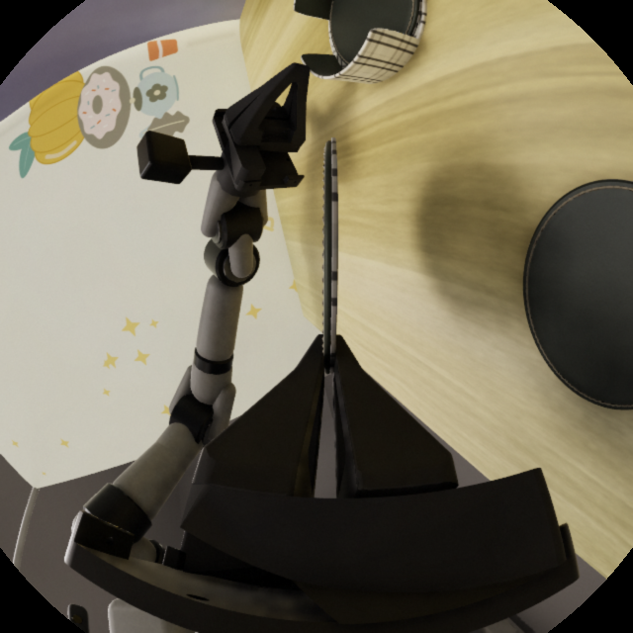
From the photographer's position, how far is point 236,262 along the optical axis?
30.7 centimetres

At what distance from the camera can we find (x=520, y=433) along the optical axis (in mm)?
136

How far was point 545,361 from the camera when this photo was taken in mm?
108

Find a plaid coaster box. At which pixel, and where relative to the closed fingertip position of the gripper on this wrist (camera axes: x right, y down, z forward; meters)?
(394, 55), offset (0.040, -0.167, -0.015)

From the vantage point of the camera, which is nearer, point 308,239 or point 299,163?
point 299,163

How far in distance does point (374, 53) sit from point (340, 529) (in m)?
0.20

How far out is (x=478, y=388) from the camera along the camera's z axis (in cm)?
17.0

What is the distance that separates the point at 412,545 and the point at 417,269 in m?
0.19

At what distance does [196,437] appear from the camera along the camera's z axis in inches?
14.43

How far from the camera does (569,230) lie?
0.251ft

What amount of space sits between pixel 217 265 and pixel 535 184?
31.9 cm

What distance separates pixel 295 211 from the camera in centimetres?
39.1

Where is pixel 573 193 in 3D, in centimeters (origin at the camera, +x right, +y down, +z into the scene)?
(10.7, -5.2, 6.8)

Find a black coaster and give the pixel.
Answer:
(329,153)

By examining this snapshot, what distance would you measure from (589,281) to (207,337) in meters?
0.40

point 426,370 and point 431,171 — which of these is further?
point 426,370

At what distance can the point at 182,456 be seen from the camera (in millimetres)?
339

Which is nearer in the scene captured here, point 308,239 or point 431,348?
point 431,348

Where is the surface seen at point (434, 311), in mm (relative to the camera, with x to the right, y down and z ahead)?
(90, -4, 193)
